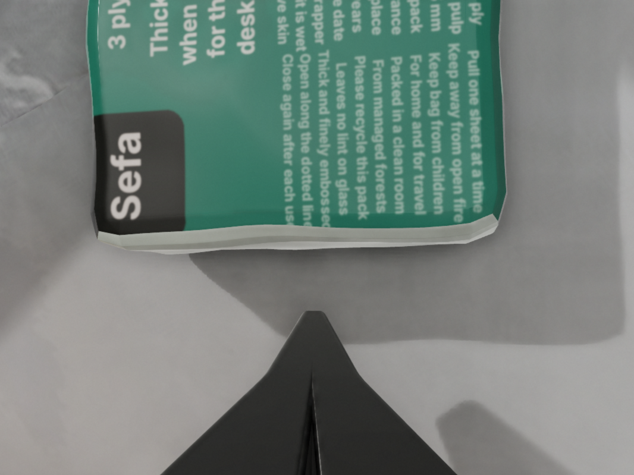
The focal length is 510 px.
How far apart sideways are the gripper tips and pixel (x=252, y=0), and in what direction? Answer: 0.014 meters to the left
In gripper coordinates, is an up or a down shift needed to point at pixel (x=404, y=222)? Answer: Up
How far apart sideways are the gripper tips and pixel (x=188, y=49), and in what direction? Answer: 0.029 meters to the left
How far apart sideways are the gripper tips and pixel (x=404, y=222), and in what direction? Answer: 0.019 meters to the right
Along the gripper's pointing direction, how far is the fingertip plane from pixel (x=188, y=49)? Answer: Approx. 0.034 meters
